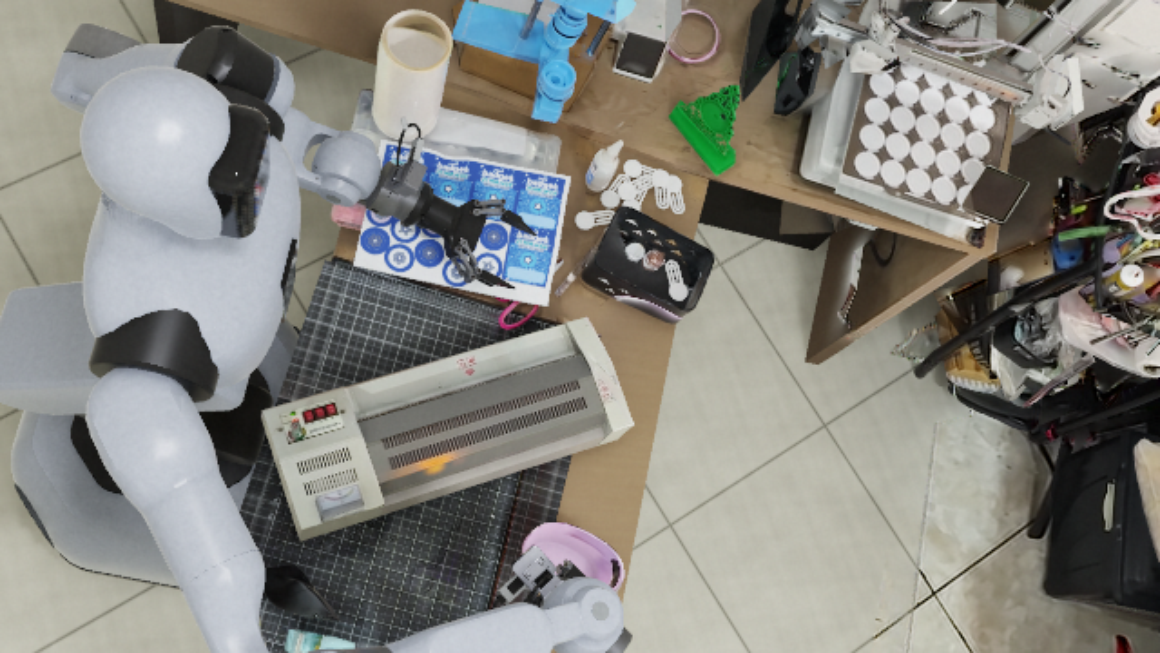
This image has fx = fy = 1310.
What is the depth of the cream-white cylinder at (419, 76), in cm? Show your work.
Real size ~ 9.6 cm
Opposite edges: (377, 68), (443, 81)
Size in the image = sqrt((443 - 377)**2 + (81 - 68)**2) = 67 px
Depth = focal length * real size / size in the image = 1310 * 9.6 / 67 = 187.7 cm
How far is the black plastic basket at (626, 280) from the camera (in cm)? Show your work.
Real size ~ 18.3 cm
Opposite edges: (598, 240), (702, 293)
Size in the image = sqrt((702 - 598)**2 + (293 - 240)**2) = 117 px
Depth = focal length * real size / size in the image = 1310 * 18.3 / 117 = 204.9 cm
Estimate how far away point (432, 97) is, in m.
1.910
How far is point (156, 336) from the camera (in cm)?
137.8
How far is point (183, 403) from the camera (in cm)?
138.0
